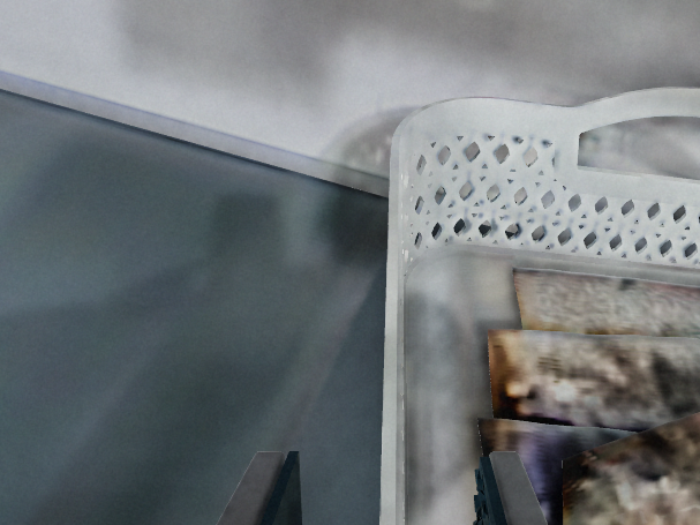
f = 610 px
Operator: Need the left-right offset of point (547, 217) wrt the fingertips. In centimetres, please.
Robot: Right by 6.6 cm
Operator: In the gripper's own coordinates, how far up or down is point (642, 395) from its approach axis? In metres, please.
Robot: Down by 0.017 m
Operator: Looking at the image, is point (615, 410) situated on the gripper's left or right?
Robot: Right
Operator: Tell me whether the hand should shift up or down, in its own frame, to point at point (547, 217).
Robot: Up
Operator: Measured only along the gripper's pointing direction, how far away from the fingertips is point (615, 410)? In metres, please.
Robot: 0.087 m
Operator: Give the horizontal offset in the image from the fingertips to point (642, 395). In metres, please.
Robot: Right by 0.089 m
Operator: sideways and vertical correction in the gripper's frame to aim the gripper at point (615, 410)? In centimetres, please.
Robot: Right by 7.7 cm, then down by 2.0 cm
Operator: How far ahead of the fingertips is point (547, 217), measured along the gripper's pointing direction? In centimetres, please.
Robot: 15.9 cm
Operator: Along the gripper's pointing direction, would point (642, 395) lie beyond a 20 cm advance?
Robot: Nope
